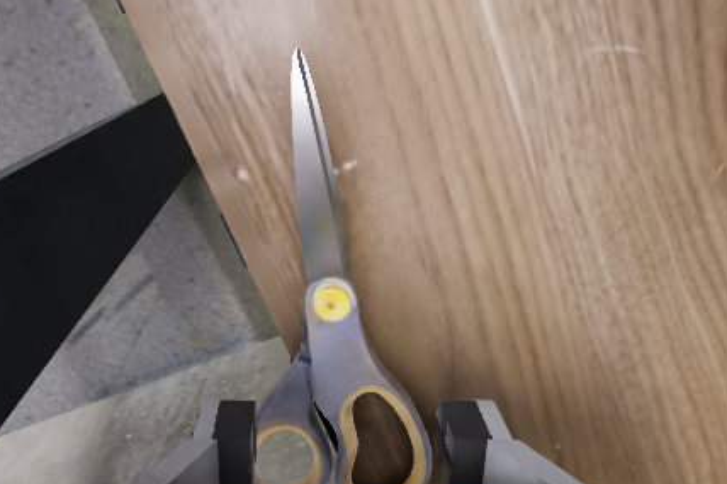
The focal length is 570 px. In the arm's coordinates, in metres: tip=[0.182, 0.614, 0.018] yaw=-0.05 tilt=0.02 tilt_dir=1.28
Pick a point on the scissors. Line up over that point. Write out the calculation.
Scissors: at (335, 357)
Spot straight below the gripper: (333, 313)
Gap right in the picture ≈ 0.001 m
Gap up in the picture ≈ -0.020 m
Picture right, in the arm's axes = (cos(yaw), sin(yaw)) = (cos(-0.05), sin(-0.05)) = (0.999, -0.050)
Picture up, in the arm's axes = (-sin(yaw), cos(yaw)) = (0.050, 0.999)
Move = gap right * picture right + gap up * picture up = 0.001 * (0.999, -0.050) + (-0.020) * (0.050, 0.999) = (0.000, -0.020) m
New position = tip + move = (0.182, 0.614) + (0.000, -0.020) = (0.182, 0.594) m
Distance to move = sqrt(0.000^2 + (-0.020)^2) = 0.02000 m
Lined up already (within 0.02 m)? 0.02000 >= 0.02, so no
